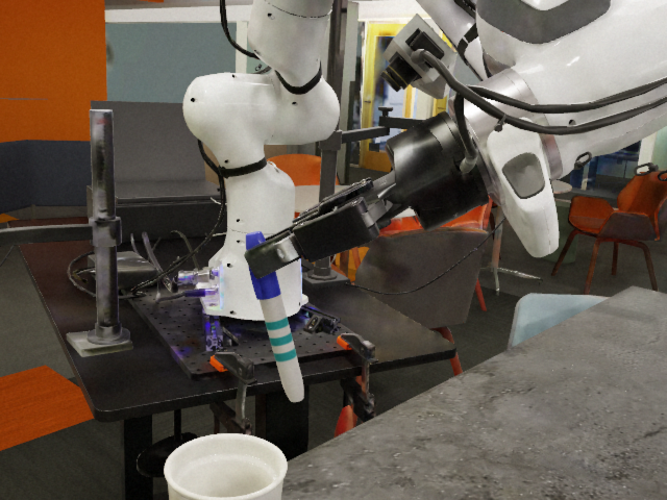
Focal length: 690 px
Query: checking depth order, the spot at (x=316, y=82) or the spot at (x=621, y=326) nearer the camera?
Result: spot at (x=316, y=82)
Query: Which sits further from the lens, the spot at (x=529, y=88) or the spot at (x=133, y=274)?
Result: spot at (x=133, y=274)
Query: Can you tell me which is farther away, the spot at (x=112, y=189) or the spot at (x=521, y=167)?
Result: spot at (x=112, y=189)
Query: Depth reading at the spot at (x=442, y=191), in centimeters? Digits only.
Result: 47.8
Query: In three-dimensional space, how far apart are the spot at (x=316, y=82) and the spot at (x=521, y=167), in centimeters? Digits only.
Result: 64.8
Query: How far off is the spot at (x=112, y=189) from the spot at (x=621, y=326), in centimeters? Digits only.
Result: 94.7
